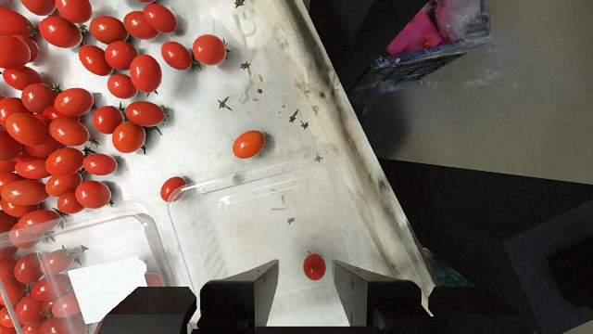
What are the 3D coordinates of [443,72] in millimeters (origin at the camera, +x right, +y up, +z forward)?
(703, 450, 1019)

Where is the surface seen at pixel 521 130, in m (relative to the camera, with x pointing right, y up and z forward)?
(1.109, 0.181, 1.051)

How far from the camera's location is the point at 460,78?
1.02m

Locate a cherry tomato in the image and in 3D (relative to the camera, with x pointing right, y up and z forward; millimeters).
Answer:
(246,149), at (-49, 17, 210)

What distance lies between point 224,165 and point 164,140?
71mm

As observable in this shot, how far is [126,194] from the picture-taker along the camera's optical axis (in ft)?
0.79

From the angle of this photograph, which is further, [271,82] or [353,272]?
[271,82]

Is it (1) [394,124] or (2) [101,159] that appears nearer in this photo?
(2) [101,159]

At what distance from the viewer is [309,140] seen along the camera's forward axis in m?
0.23

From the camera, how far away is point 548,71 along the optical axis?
1.03 m

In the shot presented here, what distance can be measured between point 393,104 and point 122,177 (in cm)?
107.6

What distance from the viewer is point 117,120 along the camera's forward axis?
21.7 centimetres

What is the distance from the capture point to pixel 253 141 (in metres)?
0.21

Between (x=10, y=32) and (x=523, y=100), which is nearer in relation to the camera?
(x=10, y=32)

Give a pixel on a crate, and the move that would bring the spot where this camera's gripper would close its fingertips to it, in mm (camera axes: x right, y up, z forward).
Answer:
(393, 69), offset (342, 436, 586)

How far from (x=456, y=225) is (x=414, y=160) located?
2.661 ft

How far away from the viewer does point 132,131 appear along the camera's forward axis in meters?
0.21

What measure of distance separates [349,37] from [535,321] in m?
0.46

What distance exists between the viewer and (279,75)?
228 mm
